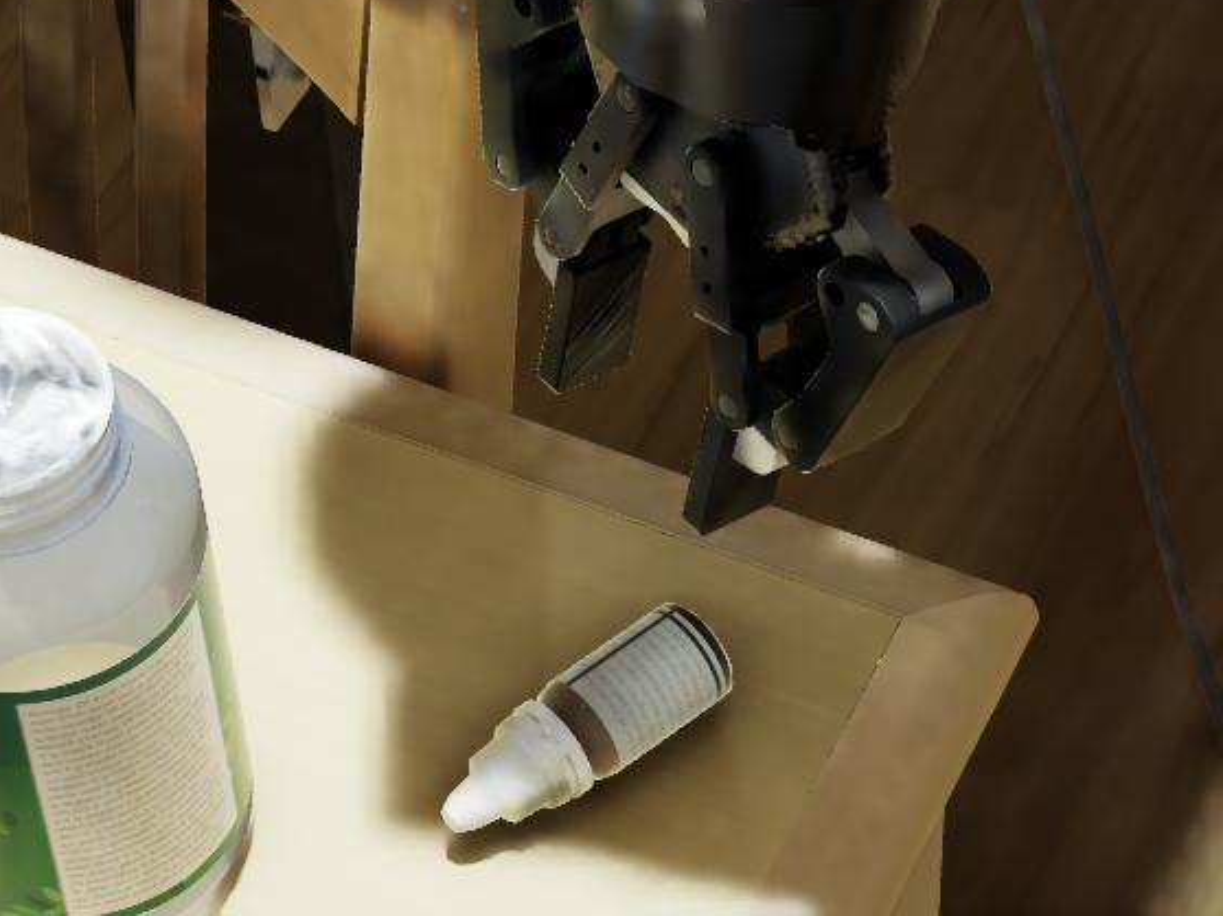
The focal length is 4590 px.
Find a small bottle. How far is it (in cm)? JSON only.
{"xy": [667, 643], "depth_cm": 105.7}
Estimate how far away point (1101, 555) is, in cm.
205.9
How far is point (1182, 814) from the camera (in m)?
1.97
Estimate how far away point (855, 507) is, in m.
2.08
